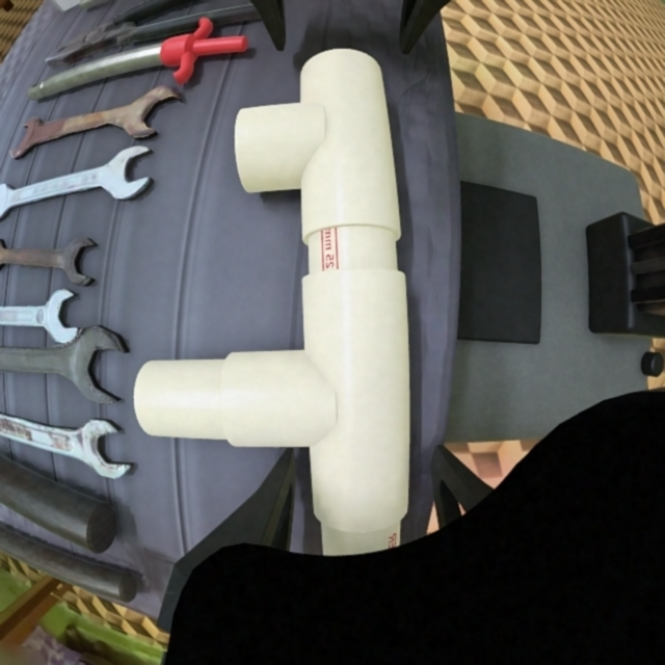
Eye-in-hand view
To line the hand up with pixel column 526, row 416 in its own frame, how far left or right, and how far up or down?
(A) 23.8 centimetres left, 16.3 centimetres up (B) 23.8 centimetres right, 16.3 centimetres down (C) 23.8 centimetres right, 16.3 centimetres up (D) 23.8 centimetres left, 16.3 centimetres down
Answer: B
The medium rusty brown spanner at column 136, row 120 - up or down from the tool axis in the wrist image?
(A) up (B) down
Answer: A
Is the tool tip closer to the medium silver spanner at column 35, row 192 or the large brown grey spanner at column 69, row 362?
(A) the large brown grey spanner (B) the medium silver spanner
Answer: A
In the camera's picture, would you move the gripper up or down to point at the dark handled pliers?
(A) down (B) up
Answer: B
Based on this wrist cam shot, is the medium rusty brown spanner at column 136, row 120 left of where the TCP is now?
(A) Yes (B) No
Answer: A
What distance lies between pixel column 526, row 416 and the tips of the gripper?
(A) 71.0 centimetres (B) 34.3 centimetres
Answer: B
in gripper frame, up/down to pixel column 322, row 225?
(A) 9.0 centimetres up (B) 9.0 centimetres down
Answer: A
